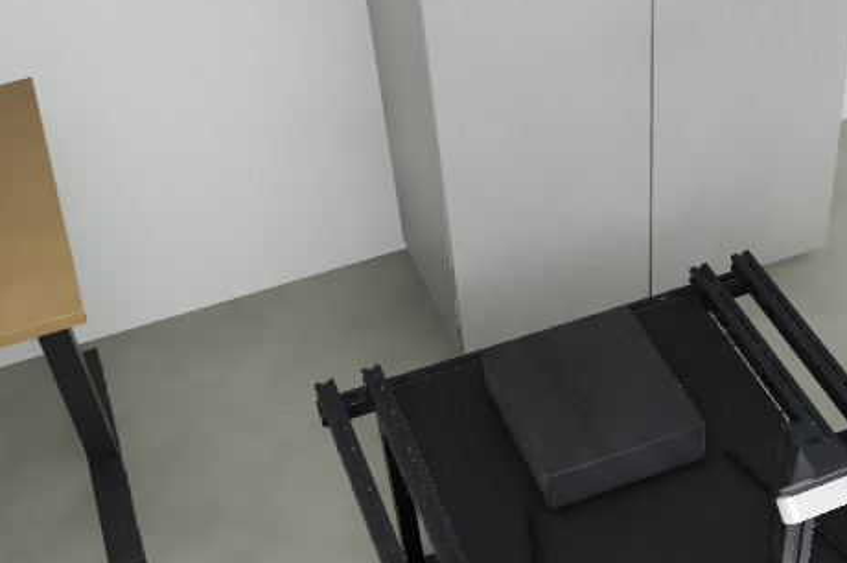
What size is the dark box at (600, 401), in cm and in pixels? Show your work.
Actual size ≈ 24.1 cm
Edges: (510, 432), (673, 376)
Size in pixels = √((673 − 510)² + (432 − 376)²) = 172 px
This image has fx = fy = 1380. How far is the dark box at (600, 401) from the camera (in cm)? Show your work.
Depth = focal length × actual size / size in pixels = 1380 × 24.1 / 172 = 193.4 cm
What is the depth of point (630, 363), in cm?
195.4
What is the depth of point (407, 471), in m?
1.905
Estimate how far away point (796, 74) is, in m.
2.851
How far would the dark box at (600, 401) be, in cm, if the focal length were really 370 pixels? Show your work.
Depth = focal length × actual size / size in pixels = 370 × 24.1 / 172 = 51.8 cm
